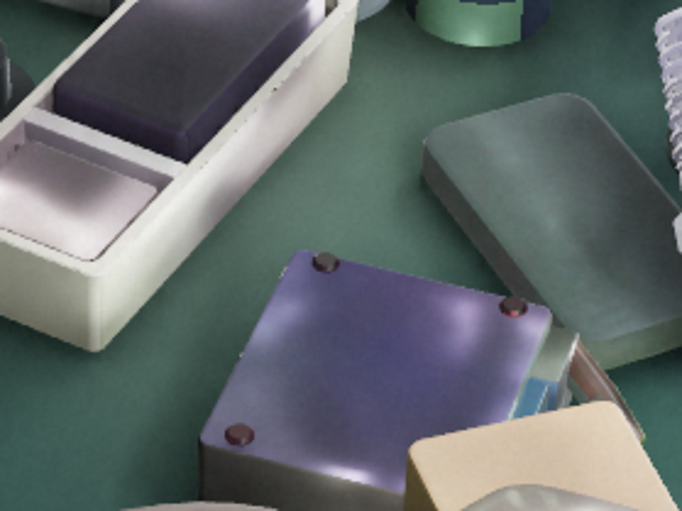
The surface at column 517, row 57 is how far from the surface at column 519, row 6? Reply in plain English.

It comes to 1.9 centimetres.

Find the distance between the surface at column 69, row 338 and the camera. Reply in plain English.

Depth: 105.7 centimetres.

what depth is the surface at column 517, row 57 at
Reply in plain English.

Roughly 118.2 centimetres.

From the camera, how far is the surface at column 37, row 336? Reply in plain English.

Close to 106.3 centimetres.

What's the depth of the surface at column 209, row 495 in this frame? Reply in plain English.

About 98.9 centimetres from the camera.

Can you tell how far the surface at column 458, row 204 is from the camera? Reply in plain English.

It's about 110.1 centimetres away.

